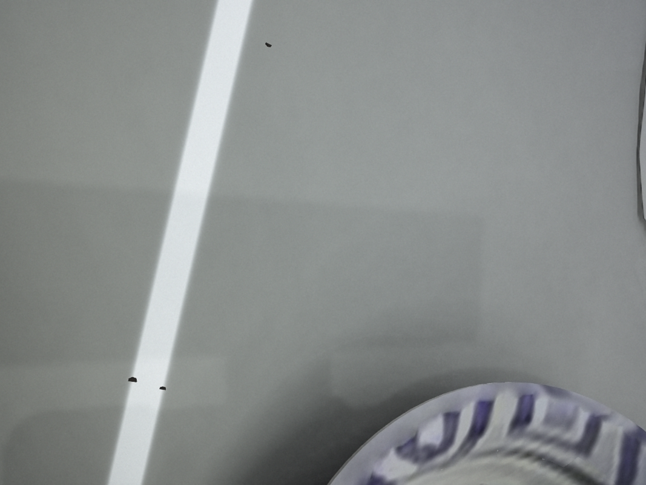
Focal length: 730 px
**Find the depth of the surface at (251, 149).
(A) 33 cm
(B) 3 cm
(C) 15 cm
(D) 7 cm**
C

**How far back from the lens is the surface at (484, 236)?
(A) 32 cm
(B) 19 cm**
B

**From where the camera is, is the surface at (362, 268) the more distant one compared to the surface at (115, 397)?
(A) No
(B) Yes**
B

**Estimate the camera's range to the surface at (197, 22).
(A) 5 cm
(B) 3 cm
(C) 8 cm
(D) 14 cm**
D

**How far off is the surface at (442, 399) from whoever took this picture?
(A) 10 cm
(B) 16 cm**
B

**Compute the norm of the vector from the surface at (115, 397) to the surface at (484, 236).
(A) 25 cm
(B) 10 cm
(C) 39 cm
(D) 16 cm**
B

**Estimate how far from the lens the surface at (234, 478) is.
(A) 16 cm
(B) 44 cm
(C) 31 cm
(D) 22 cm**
A

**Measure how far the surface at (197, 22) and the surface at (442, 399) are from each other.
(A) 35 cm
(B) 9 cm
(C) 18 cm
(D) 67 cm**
B

